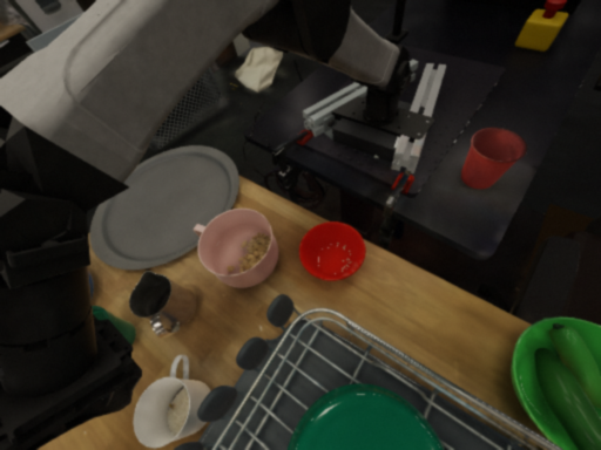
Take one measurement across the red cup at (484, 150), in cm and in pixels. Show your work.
Actual span ≈ 7.8 cm
Endpoints: (472, 137), (504, 172)
Span in pixels = √((504 − 472)² + (172 − 137)²) = 47 px
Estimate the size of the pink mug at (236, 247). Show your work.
Actual span ≈ 13.8 cm
Endpoints: (224, 212), (251, 286)
Span in pixels = √((251 − 224)² + (286 − 212)²) = 79 px
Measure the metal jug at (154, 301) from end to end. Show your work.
Actual span ≈ 10.2 cm
Endpoints: (133, 288), (187, 321)
Span in pixels = √((187 − 133)² + (321 − 288)²) = 63 px
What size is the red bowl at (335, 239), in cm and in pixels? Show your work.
Actual span ≈ 11.2 cm
Endpoints: (299, 251), (365, 251)
Span in pixels = 365 − 299 = 66 px
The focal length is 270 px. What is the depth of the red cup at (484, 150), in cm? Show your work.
Distance = focal length × actual span / span in pixels = 270 × 7.8 / 47 = 44.8 cm
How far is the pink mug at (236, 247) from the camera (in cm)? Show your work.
Distance = focal length × actual span / span in pixels = 270 × 13.8 / 79 = 47.2 cm
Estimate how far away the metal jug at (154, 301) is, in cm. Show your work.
Distance = focal length × actual span / span in pixels = 270 × 10.2 / 63 = 43.7 cm
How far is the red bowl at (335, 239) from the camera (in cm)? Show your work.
Distance = focal length × actual span / span in pixels = 270 × 11.2 / 66 = 45.8 cm
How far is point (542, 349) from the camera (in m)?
0.37
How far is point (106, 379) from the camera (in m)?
0.22
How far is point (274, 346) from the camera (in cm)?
41.1
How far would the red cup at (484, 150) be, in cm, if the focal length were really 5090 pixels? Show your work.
Distance = focal length × actual span / span in pixels = 5090 × 7.8 / 47 = 844.7 cm
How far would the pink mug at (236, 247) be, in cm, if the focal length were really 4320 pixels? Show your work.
Distance = focal length × actual span / span in pixels = 4320 × 13.8 / 79 = 754.6 cm
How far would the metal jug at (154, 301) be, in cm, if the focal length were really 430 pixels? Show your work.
Distance = focal length × actual span / span in pixels = 430 × 10.2 / 63 = 69.6 cm
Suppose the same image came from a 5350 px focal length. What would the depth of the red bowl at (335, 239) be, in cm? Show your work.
Distance = focal length × actual span / span in pixels = 5350 × 11.2 / 66 = 907.9 cm
